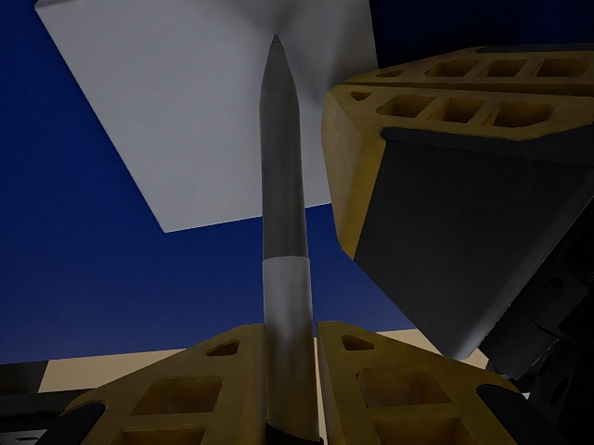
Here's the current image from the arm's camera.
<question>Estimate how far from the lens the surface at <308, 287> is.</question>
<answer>~0.095 meters</answer>
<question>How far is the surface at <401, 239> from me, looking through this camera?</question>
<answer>~0.097 meters</answer>
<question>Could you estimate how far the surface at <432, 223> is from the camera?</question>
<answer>~0.089 meters</answer>
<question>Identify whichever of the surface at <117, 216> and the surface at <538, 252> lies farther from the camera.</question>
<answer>the surface at <117, 216></answer>
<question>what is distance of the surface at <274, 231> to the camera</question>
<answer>~0.096 meters</answer>
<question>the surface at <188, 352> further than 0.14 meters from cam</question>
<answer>no</answer>
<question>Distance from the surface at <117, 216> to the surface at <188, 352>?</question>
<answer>~0.098 meters</answer>
